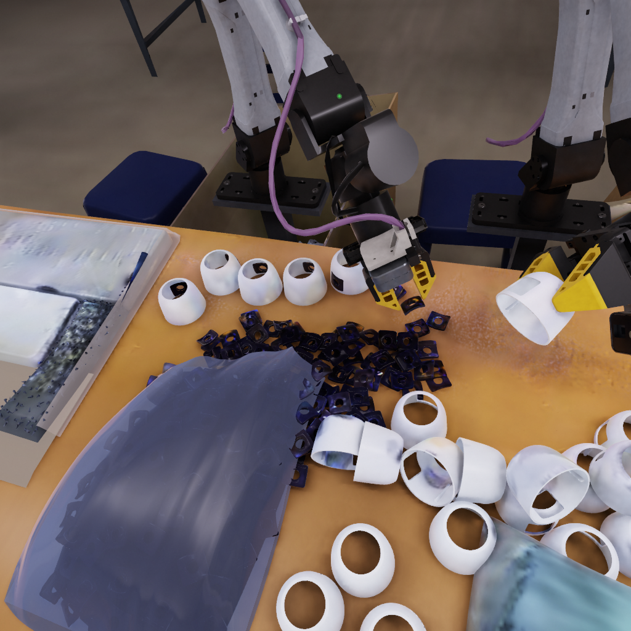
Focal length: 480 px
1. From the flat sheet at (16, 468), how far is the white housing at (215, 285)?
I'd say 357 millimetres.
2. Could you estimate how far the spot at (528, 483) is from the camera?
Roughly 438 millimetres.
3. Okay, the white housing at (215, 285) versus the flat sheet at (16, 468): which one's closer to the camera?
the flat sheet
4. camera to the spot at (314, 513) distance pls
539 millimetres from the camera.
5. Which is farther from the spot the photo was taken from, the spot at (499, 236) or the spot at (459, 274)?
The spot at (499, 236), it's more distant.
